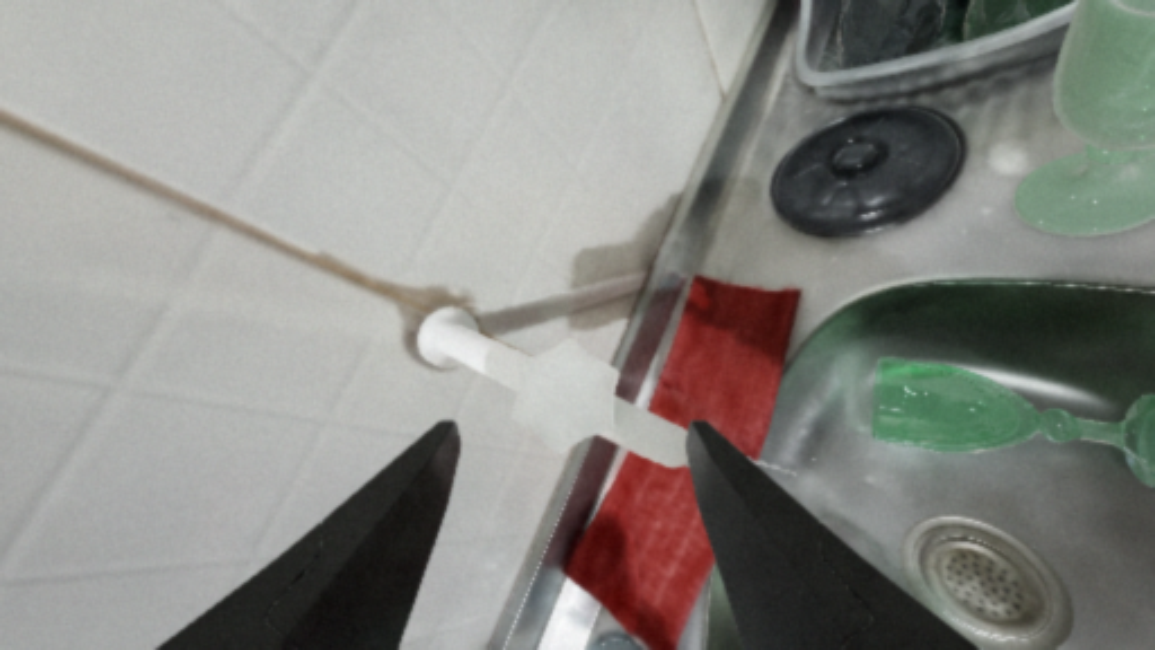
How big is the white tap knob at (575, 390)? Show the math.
Actual size ≈ 3.0 cm
Endpoints: (512, 419), (618, 371)
Size in the image = √((618 - 512)² + (419 - 371)²) = 116 px
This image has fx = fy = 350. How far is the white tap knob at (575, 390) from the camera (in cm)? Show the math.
Distance from the camera = focal length · actual size / size in the image = 350 · 3.0 / 116 = 9.1 cm
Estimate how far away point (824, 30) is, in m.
0.394
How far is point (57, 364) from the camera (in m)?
0.118
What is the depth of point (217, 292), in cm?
14.2
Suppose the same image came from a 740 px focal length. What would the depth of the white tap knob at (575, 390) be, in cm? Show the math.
Distance from the camera = focal length · actual size / size in the image = 740 · 3.0 / 116 = 19.1 cm
